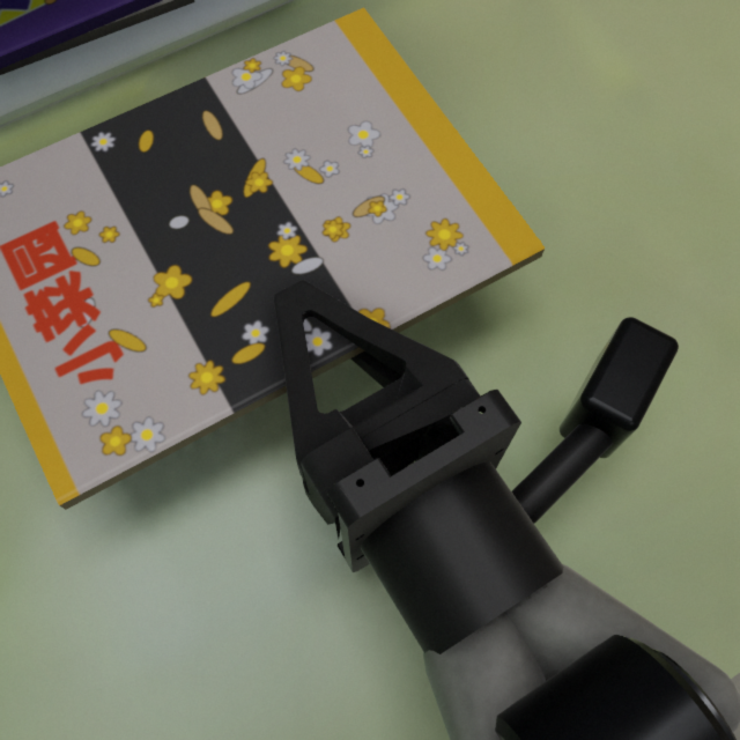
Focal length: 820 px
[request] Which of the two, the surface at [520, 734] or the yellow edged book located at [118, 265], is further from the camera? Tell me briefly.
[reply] It's the yellow edged book located at [118, 265].
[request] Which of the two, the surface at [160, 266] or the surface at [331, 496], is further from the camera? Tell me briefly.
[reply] It's the surface at [160, 266].
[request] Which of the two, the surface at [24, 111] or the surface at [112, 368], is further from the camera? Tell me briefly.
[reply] It's the surface at [24, 111].
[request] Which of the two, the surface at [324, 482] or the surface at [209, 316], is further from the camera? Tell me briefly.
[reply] It's the surface at [209, 316].
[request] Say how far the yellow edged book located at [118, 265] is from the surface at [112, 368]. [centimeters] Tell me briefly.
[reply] I get 4.5 centimetres.
